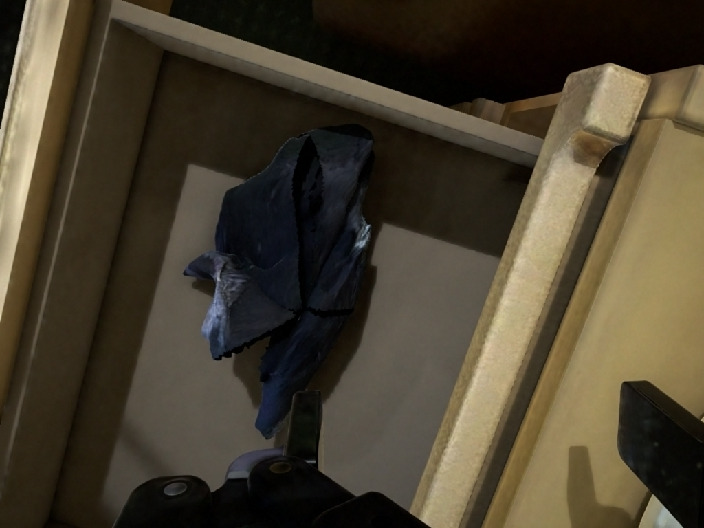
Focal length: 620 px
distance the crumpled dark cloth seen at (298, 208) and point (251, 337)
I need it in meters. A rough figure will do. Use a full sentence.

distance from the crumpled dark cloth seen at (298, 208) to point (251, 337) is roughly 0.07 metres

For this image, determine the depth of the crumpled dark cloth seen at (298, 208). I need it in meters. A rough figure will do. Use a full sentence.

Seen from the camera, the crumpled dark cloth seen at (298, 208) lies at a depth of 0.32 metres.

How much farther into the scene does point (695, 208) lie than point (625, 419) (meters)? A rough figure will do. Use a full sentence.

Point (695, 208) is farther from the camera than point (625, 419) by 0.05 metres.

